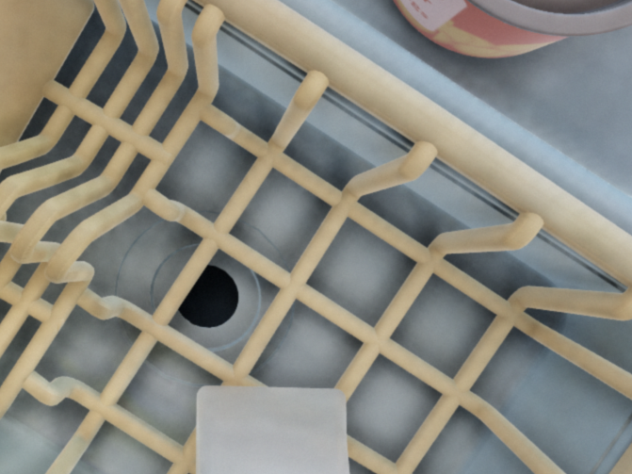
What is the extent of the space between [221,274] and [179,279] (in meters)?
0.036

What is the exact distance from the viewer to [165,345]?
0.738ft

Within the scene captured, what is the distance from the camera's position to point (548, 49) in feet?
0.735

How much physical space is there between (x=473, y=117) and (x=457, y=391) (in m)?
0.082

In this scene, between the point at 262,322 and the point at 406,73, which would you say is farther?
the point at 262,322

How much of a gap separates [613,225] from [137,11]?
0.337ft

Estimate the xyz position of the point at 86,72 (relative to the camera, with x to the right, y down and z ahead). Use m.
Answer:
(-0.054, -0.039, 0.194)

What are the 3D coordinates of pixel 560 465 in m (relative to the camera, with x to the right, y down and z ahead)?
(0.055, 0.051, 0.192)

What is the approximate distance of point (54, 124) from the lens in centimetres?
19.5

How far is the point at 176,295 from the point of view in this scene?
0.700ft

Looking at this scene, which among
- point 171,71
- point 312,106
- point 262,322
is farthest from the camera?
point 262,322

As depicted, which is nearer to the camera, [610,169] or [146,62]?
[146,62]

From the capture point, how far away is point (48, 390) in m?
0.200

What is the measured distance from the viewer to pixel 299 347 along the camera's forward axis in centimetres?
22.6

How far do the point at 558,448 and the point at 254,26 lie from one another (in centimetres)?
11.8

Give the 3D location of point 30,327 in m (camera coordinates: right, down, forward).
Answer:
(-0.076, 0.024, 0.220)

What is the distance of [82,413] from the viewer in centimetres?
22.3

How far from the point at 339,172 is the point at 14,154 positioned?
83mm

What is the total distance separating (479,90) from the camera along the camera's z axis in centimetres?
22.2

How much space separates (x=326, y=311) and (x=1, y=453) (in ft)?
0.288

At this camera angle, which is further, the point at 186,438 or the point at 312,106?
the point at 186,438

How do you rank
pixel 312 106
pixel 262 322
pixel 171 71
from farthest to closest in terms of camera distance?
pixel 262 322 → pixel 171 71 → pixel 312 106

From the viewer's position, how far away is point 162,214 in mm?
198
